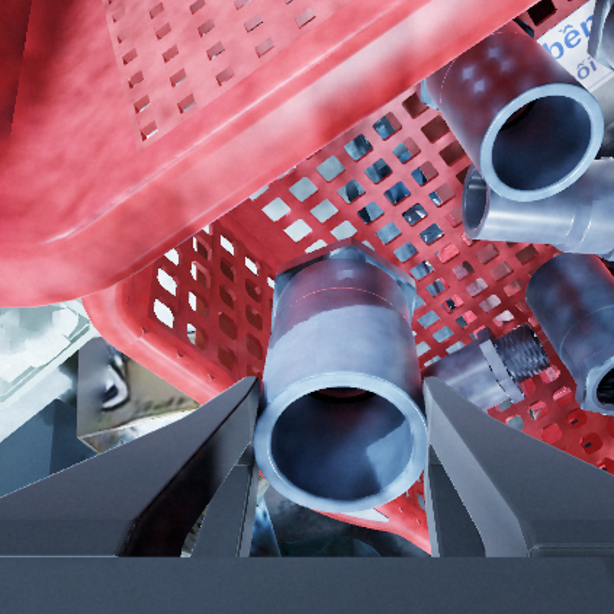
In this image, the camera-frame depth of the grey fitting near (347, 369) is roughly 14 centimetres.
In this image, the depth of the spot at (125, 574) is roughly 7 centimetres.
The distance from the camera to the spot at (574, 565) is 7 centimetres.
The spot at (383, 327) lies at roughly 15 centimetres from the camera.
